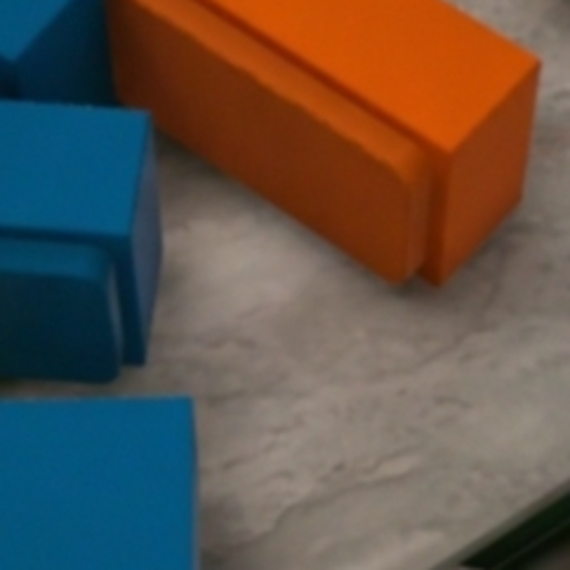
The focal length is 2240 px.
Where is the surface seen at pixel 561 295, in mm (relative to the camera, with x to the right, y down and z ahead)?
(38, 1, 308)

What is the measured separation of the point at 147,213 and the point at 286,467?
0.038 m

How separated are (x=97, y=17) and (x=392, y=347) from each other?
2.35 inches

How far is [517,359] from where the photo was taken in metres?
0.302

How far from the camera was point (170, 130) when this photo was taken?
317 millimetres

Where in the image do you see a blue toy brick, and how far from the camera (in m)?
(29, 566), 0.259 m

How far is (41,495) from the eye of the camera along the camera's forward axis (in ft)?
0.865

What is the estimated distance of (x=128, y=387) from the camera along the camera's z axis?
0.300 m

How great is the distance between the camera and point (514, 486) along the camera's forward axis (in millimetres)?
292

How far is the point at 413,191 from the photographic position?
28.5 centimetres

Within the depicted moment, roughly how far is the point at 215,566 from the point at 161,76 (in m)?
0.069

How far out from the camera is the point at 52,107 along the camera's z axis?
0.285 m

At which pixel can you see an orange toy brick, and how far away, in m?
(399, 64), 0.288 m

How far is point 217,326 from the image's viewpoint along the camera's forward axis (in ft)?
1.001

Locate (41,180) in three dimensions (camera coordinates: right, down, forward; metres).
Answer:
(-0.030, -0.013, 0.279)

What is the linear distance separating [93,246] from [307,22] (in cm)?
4.2
